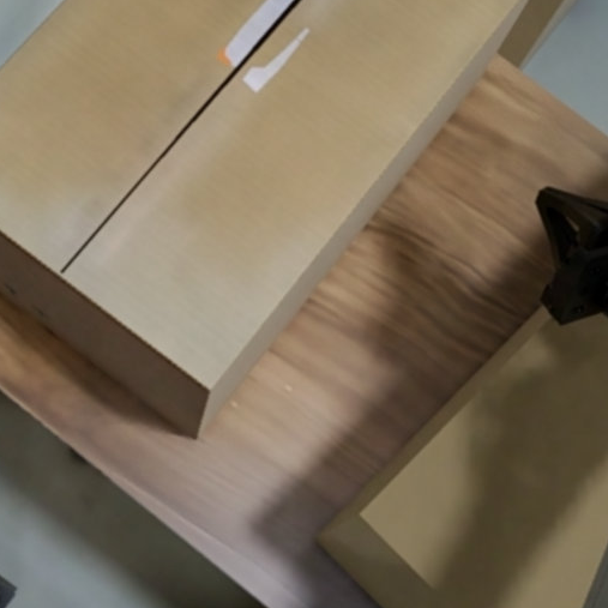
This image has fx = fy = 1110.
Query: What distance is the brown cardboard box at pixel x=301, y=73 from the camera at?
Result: It's 0.895 metres away.
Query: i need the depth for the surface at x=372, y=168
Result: Its depth is about 0.880 metres.
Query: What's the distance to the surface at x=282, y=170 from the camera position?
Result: Roughly 0.869 metres from the viewpoint.
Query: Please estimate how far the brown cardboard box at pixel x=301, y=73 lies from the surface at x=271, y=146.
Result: It comes to 0.068 metres.
